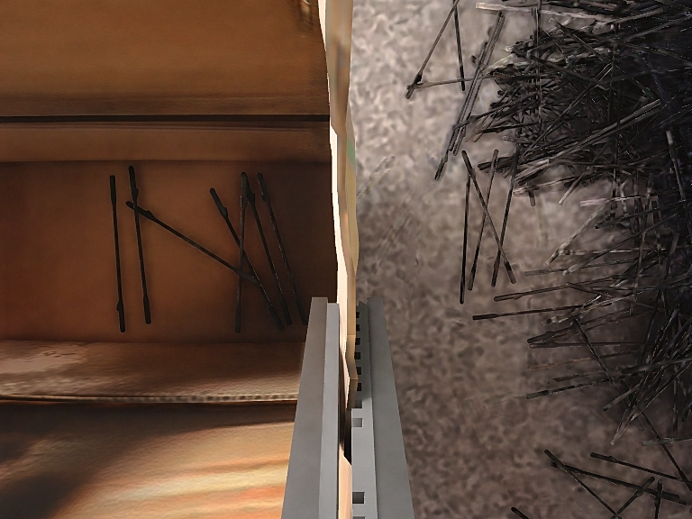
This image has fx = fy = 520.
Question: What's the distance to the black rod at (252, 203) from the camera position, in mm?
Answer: About 383 mm

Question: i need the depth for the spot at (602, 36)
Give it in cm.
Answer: About 41.4 cm

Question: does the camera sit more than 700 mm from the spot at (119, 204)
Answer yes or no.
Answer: No

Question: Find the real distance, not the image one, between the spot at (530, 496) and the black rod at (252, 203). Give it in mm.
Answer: About 346 mm

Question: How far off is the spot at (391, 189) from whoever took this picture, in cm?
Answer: About 43.5 cm

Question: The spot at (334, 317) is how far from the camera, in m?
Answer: About 0.116 m

